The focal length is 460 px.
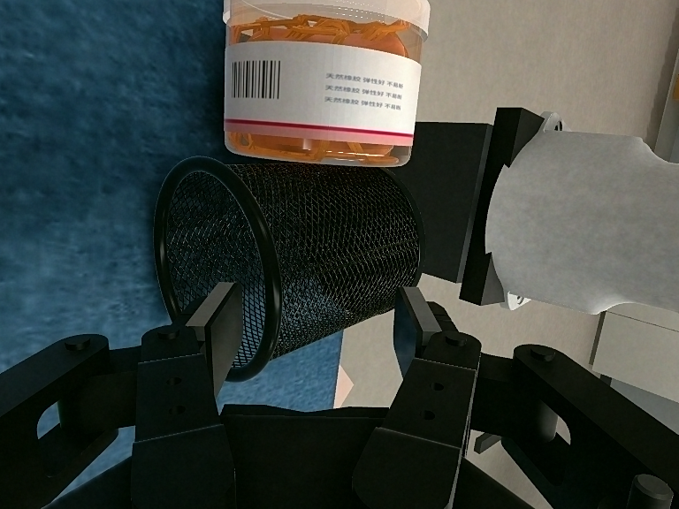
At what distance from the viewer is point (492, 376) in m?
0.105

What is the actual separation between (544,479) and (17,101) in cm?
20.2

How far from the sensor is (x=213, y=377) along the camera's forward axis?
0.120 meters

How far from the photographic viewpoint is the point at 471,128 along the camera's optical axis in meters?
0.398

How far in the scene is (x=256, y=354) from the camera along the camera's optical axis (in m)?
0.163

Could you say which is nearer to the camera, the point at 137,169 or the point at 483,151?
the point at 137,169

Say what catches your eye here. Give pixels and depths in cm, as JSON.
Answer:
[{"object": "black mesh pencil cup", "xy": [361, 247], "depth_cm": 24.2}]

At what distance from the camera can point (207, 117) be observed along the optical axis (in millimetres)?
216

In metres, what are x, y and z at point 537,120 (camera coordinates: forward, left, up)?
(0.399, -0.172, 0.116)

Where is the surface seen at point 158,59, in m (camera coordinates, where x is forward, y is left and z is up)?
(0.196, 0.077, 0.083)

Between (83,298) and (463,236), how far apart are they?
0.304m

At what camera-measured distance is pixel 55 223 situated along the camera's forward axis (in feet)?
0.600

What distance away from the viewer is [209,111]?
0.710 ft

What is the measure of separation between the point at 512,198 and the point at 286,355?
0.225 meters

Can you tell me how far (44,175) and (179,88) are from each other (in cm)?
6.6

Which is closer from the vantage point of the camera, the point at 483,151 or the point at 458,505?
the point at 458,505

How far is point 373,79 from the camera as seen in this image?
0.169 meters

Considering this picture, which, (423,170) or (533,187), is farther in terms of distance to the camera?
(423,170)
